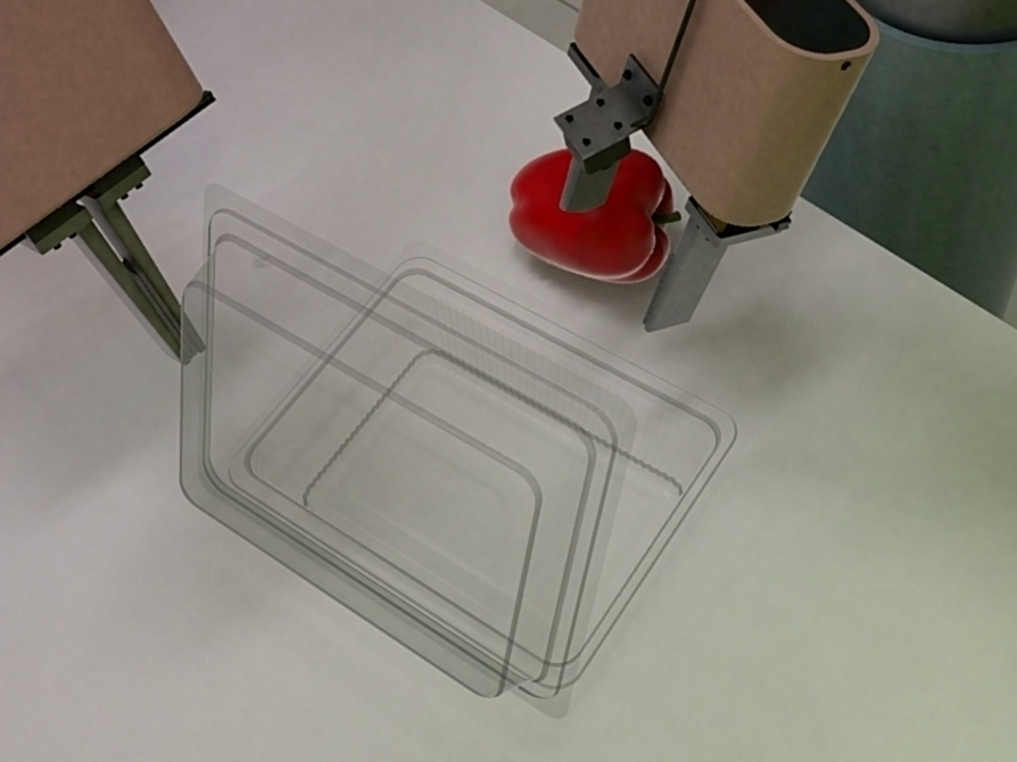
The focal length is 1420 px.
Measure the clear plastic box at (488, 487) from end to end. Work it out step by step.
Real size ≈ 25.4 cm
Endpoints: (181, 330), (661, 576)
Size in the image = √((661 - 181)² + (576 - 330)²) = 539 px
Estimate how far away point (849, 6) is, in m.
0.572
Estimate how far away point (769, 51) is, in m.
0.548
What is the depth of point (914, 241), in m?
0.978
